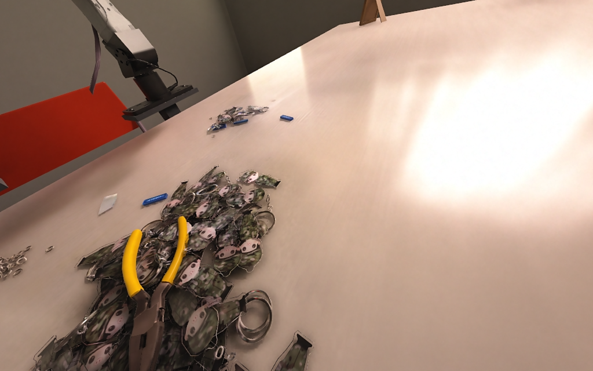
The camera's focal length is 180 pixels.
| distance camera to the yellow handled needle nose pliers at (x=145, y=313) | 0.114 meters |
| viewer distance to pixel (x=488, y=233) | 0.134 meters |
| farther of pixel (x=208, y=224) and pixel (x=542, y=14) | Pixel (x=542, y=14) |
| camera depth of pixel (x=141, y=259) | 0.147 meters |
| measured distance pixel (x=141, y=259) to the yellow handled needle nose pliers at (x=145, y=313) | 0.051 meters |
| lens-to-pixel (x=153, y=185) distance | 0.259 meters |
